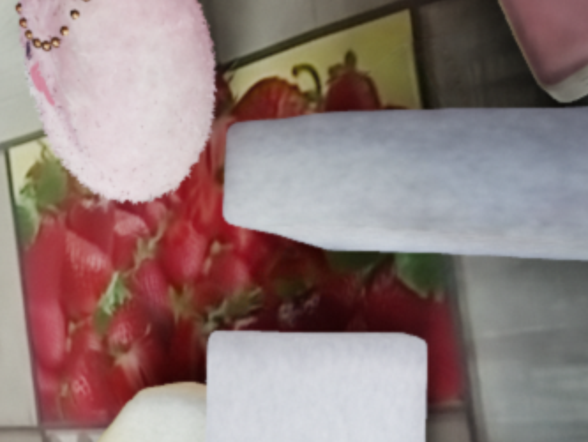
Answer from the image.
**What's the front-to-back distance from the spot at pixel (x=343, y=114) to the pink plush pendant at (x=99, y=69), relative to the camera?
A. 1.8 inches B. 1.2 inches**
B

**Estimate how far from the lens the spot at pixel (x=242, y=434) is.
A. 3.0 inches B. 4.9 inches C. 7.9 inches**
B

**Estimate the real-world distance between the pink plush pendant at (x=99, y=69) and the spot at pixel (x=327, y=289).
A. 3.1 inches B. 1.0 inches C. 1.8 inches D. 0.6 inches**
A

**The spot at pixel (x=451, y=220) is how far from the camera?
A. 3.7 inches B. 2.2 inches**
A

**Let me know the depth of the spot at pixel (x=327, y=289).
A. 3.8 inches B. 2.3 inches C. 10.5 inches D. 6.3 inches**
D

